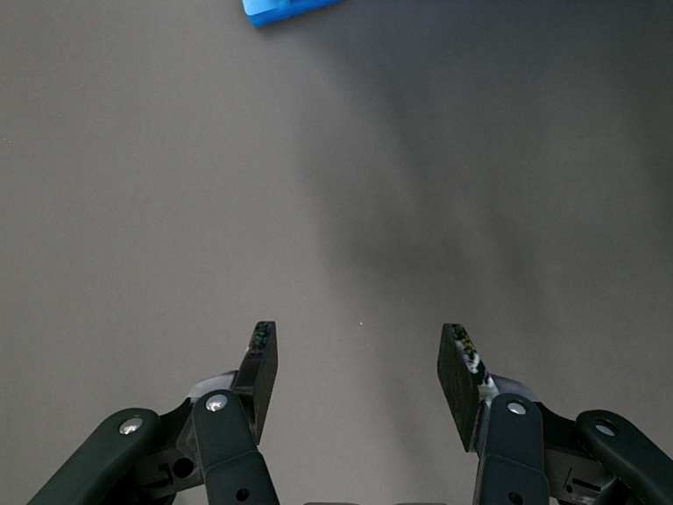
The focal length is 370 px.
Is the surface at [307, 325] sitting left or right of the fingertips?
left
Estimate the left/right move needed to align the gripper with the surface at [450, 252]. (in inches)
right: 2.6 inches
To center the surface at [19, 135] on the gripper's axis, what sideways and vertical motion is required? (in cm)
left: 23.1 centimetres, then up: 6.4 centimetres
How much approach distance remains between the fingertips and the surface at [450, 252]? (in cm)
9.6 centimetres
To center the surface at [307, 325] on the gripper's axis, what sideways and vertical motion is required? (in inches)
left: 1.0 inches, then down: 2.1 inches
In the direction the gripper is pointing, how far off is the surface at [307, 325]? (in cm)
8.9 centimetres
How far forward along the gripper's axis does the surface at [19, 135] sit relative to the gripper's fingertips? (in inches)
6.0 inches
